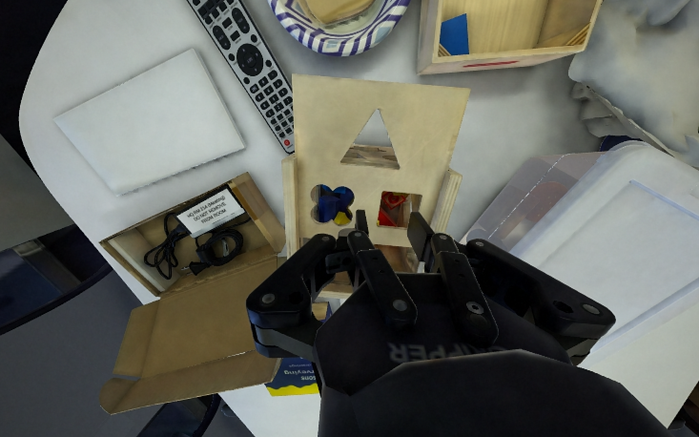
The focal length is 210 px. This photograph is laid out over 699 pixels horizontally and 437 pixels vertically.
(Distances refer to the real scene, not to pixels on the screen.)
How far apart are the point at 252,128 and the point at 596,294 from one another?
0.456 metres

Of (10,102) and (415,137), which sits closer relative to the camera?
(415,137)

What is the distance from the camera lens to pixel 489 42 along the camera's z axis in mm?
238

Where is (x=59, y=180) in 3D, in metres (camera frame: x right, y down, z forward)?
(-0.460, -0.060, 0.330)

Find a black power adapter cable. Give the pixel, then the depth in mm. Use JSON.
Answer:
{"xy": [202, 250], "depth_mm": 344}

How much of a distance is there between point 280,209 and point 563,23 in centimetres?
37.9

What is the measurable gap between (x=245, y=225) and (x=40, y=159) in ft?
1.034

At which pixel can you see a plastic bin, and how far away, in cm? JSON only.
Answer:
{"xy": [536, 193], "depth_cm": 24.5}

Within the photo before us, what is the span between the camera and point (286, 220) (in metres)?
0.185

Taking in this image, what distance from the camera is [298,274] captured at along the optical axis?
90 millimetres

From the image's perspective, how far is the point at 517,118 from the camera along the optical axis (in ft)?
0.891

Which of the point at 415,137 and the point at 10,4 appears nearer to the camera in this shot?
the point at 415,137

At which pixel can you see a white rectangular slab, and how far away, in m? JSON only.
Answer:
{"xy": [129, 142], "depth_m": 0.293}

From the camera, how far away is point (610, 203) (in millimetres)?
194

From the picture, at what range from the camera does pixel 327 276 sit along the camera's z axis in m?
0.124

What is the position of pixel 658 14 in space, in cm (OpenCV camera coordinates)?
(25.6, -17.0, 18.3)

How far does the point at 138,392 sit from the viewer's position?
0.287m

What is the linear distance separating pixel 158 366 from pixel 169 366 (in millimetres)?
22

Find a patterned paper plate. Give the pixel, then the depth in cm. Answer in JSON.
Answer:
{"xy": [298, 11], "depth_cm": 22.2}

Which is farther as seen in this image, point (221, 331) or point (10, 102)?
point (10, 102)

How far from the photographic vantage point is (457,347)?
66 millimetres
